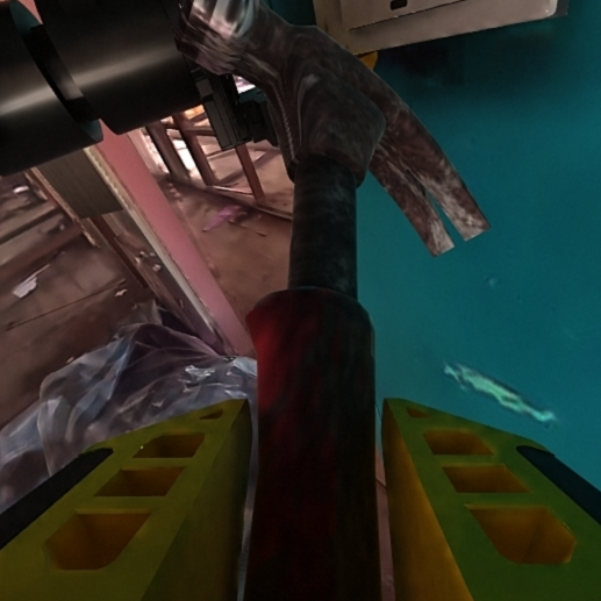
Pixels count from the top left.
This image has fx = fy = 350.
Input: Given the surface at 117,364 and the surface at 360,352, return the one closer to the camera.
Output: the surface at 360,352
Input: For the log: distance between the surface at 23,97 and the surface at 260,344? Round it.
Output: About 15 cm, straight-line.
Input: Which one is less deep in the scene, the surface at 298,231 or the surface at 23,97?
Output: The surface at 298,231 is closer to the camera.
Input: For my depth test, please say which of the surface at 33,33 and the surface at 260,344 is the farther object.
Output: The surface at 33,33, it's more distant.
